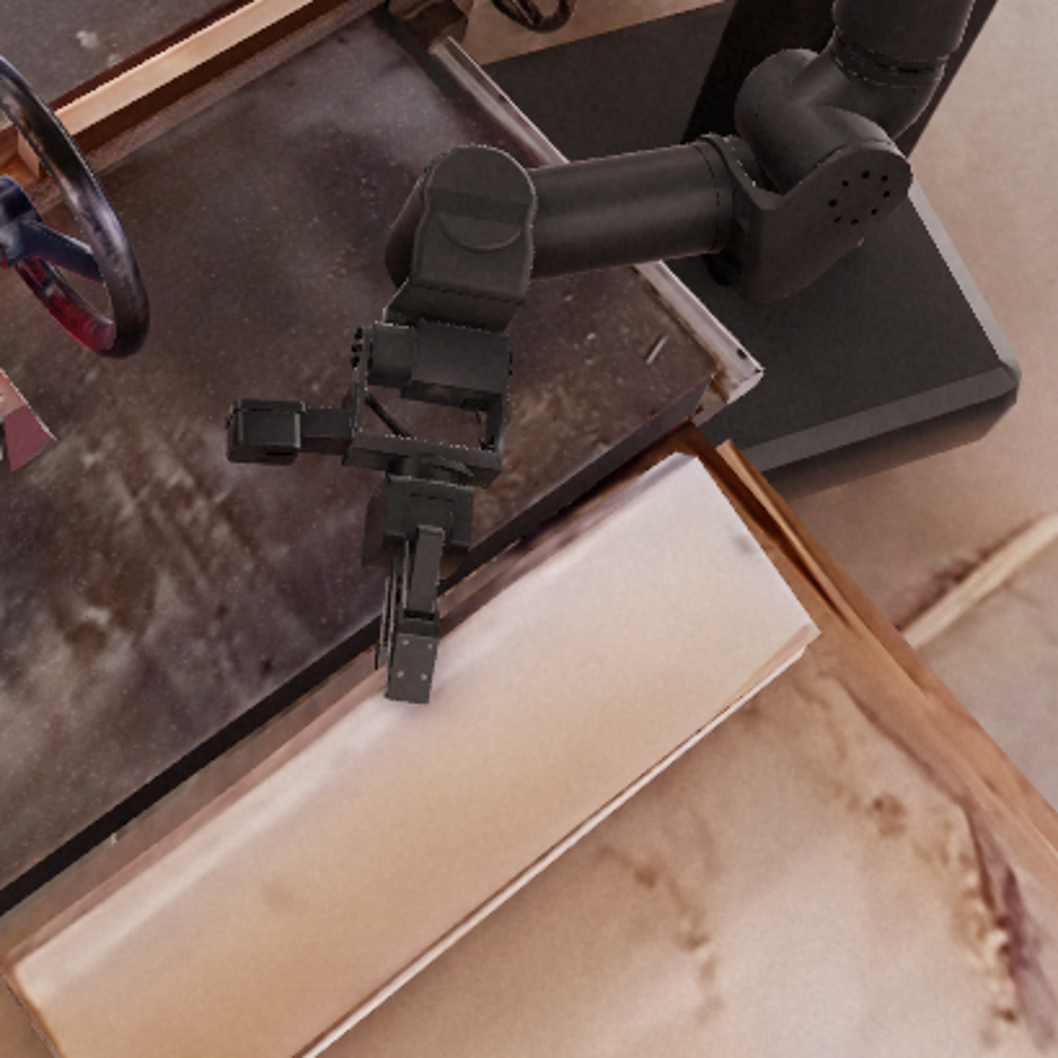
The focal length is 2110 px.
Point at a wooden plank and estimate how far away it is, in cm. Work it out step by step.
Location: (526, 738)
Opposite edges: (336, 703), (485, 898)
Apparent span = sqrt((485 - 336)^2 + (898 - 703)^2) = 245 px
Real span ≈ 14.4 cm
Distance = focal length * real span / apparent span = 2110 * 14.4 / 245 = 124.0 cm
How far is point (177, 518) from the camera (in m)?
1.445
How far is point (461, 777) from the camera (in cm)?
126.9
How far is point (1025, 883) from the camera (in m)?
1.356
